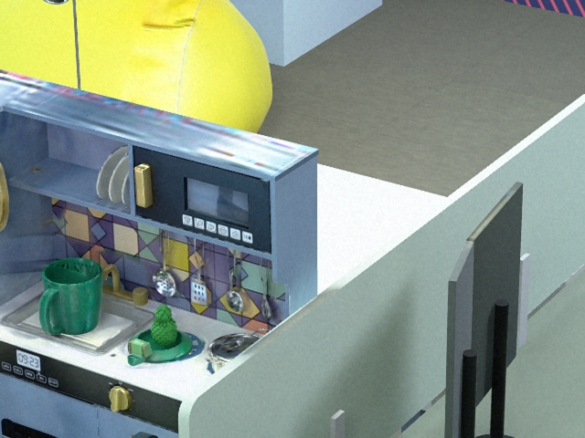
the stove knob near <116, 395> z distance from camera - 3.33 meters
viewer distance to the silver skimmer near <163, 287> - 3.51 meters
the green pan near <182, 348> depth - 3.38 meters
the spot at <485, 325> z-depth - 3.50 meters
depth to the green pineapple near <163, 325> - 3.38 meters
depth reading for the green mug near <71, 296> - 3.41 meters
